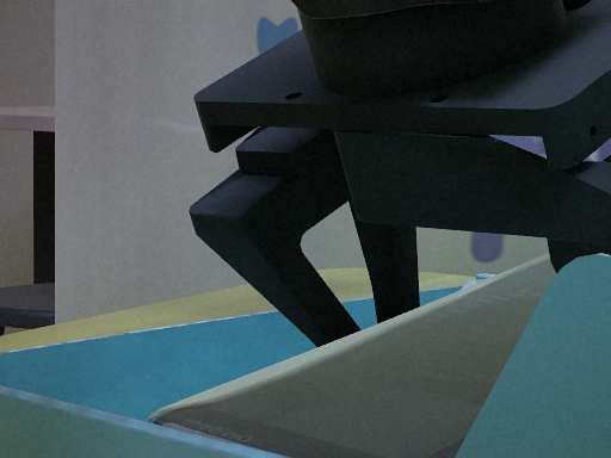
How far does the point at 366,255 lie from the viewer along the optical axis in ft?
1.436

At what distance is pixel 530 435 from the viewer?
10.16 inches

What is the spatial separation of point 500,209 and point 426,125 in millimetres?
23

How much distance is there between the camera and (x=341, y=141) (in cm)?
35.8

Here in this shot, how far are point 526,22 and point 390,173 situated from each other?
42 millimetres

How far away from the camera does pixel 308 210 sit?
16.07 inches

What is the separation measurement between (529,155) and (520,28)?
3.1 centimetres

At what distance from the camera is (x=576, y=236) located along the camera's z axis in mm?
329

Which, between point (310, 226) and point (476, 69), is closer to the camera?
point (476, 69)

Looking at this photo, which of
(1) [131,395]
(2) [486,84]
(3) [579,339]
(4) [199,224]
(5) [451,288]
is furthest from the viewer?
(5) [451,288]

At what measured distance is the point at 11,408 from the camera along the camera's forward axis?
0.338m

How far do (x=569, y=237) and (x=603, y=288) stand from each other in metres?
0.084

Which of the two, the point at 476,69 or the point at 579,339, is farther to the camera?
the point at 476,69

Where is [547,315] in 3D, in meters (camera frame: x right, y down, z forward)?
(0.037, 0.013, 0.254)

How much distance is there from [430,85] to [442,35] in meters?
0.011

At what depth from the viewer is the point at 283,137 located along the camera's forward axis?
1.359 feet

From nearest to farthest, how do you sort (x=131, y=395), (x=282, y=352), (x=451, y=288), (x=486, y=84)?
1. (x=486, y=84)
2. (x=131, y=395)
3. (x=282, y=352)
4. (x=451, y=288)

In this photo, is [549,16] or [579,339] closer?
[579,339]

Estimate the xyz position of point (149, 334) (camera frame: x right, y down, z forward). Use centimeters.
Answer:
(-4.0, 2.7, 43.3)

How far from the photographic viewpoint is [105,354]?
42.3 centimetres

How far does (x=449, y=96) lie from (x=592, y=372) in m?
0.106

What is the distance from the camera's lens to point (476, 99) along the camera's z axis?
1.103ft

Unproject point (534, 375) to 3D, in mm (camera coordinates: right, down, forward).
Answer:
(35, 22, 257)
